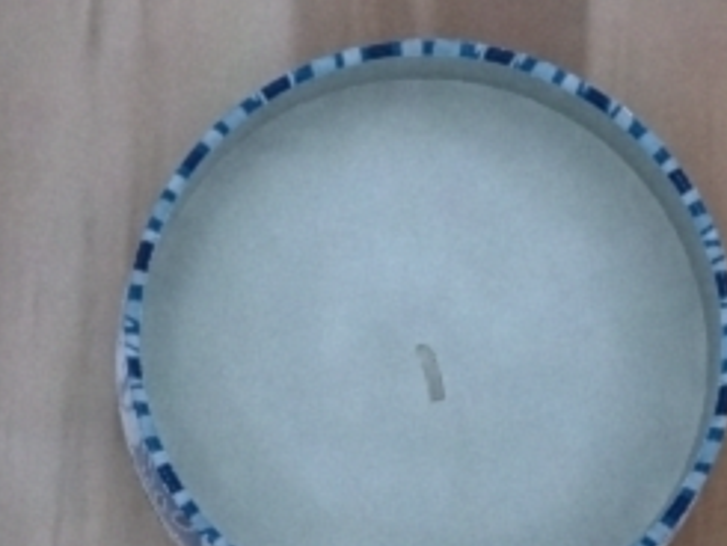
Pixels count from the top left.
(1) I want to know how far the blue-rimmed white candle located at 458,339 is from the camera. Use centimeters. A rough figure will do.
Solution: 14 centimeters
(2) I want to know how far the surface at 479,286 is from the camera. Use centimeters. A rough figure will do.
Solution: 14 centimeters
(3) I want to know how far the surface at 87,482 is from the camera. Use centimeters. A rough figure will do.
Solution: 16 centimeters
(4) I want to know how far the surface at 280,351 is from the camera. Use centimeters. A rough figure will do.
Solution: 14 centimeters
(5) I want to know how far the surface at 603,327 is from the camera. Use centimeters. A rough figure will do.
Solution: 14 centimeters
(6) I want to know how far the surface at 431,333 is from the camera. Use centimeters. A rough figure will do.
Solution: 14 centimeters
